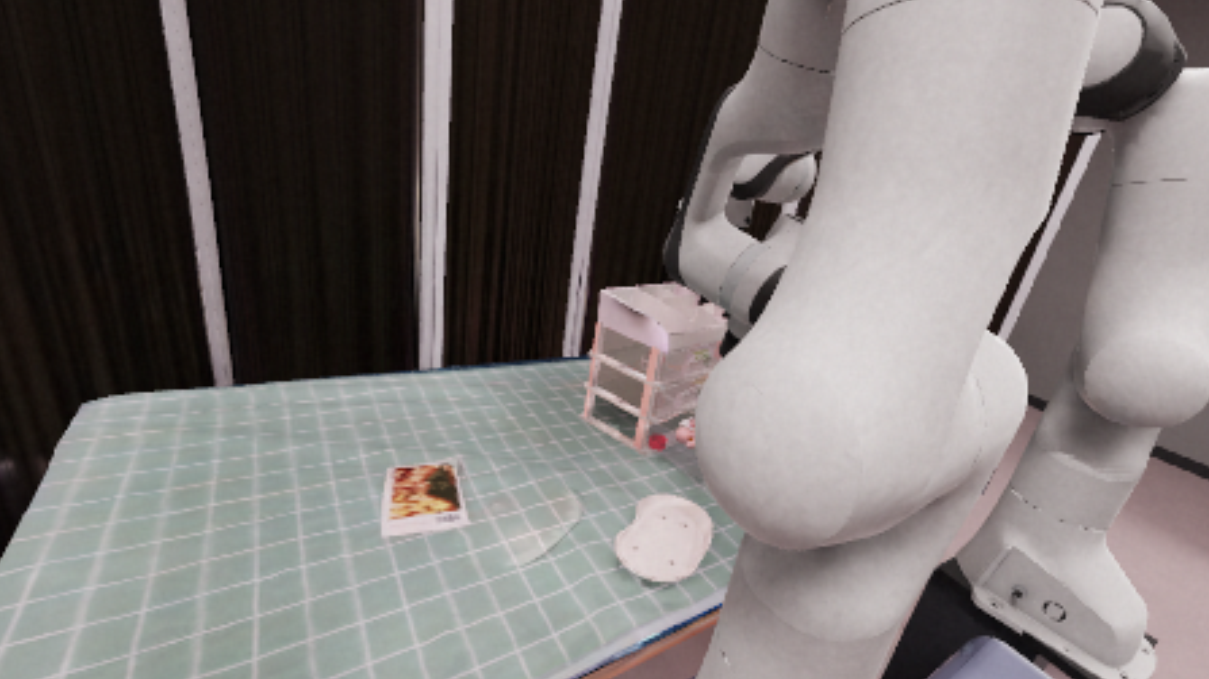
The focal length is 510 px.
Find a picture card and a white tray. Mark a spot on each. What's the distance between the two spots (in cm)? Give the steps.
Picture card: at (412, 485), depth: about 66.7 cm
White tray: at (658, 550), depth: about 63.9 cm
Offset in the image plane: about 33.3 cm
Depth offset = 66.7 - 63.9 = 2.8 cm
Straight-line distance = sqrt(offset in the image plane^2 + depth offset^2) = sqrt(33.3^2 + 2.8^2) = 33.4 cm
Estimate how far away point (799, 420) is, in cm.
20.0
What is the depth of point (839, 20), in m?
0.384
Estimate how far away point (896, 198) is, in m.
0.224
